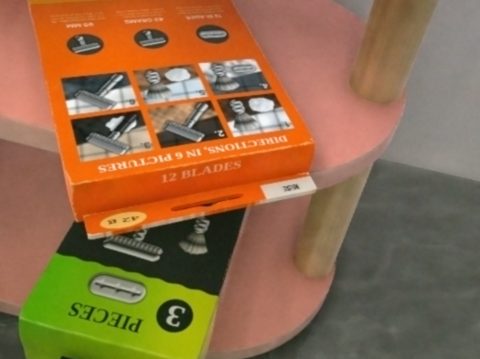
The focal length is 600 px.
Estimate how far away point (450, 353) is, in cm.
44.3
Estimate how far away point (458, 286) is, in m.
0.487
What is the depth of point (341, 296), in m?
0.460
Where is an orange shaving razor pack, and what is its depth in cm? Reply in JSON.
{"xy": [174, 83], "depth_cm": 26.5}
